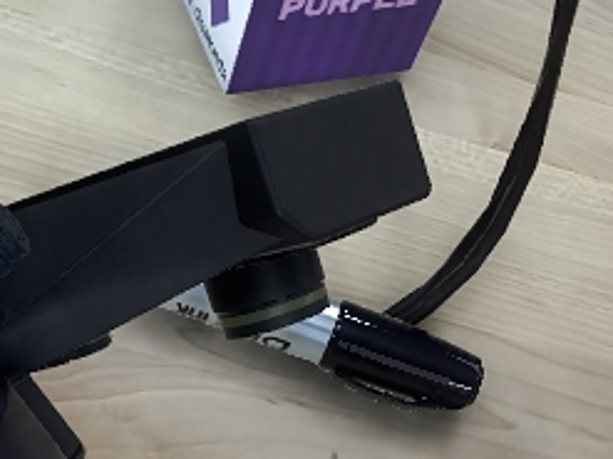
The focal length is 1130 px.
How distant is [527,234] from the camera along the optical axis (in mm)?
420

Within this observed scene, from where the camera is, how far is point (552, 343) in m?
0.393

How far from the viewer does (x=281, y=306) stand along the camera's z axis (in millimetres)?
185

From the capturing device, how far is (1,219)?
5.92 inches

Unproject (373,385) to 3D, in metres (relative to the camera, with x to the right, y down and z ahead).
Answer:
(0.021, 0.049, 0.354)

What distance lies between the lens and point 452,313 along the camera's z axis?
0.390m

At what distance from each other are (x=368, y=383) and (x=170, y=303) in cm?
6.7

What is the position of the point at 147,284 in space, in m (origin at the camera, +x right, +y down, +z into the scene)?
(-0.024, 0.008, 0.170)

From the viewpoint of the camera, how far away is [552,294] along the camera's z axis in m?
0.406

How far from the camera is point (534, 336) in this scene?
1.290 ft

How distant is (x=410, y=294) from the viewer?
37.8 cm

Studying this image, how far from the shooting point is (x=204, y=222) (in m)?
0.168

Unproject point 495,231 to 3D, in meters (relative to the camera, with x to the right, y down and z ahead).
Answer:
(0.060, 0.001, 0.364)

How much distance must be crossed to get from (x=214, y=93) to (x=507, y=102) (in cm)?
12.0
